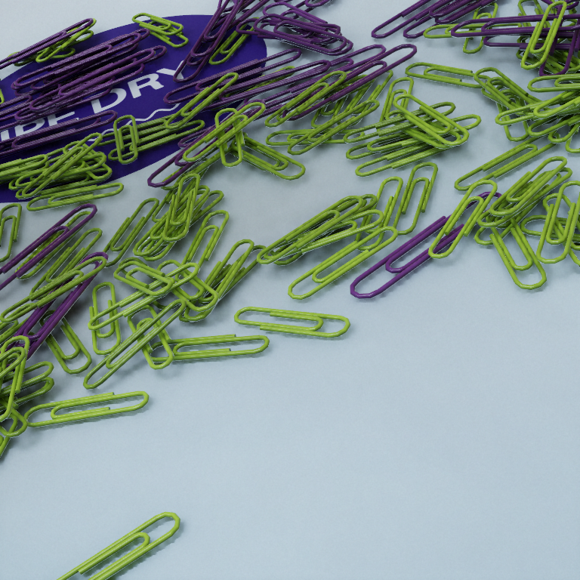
Quick one: depth of the green clip at (504, 78)? In millimeters, please. Answer: About 367 millimetres.
Quick one: depth of the purple clip at (308, 25)? In millimeters, please. Answer: About 430 millimetres.
Quick one: depth of the surface at (369, 111)? In millimeters, please. Answer: About 378 millimetres.
Quick one: depth of the surface at (130, 138)? In millimeters, please. Answer: About 414 millimetres.
Quick one: depth of the surface at (150, 66)? In millimeters, please. Answer: About 459 millimetres.
Quick one: depth of the surface at (143, 333)? In millimeters, please. Answer: About 319 millimetres.
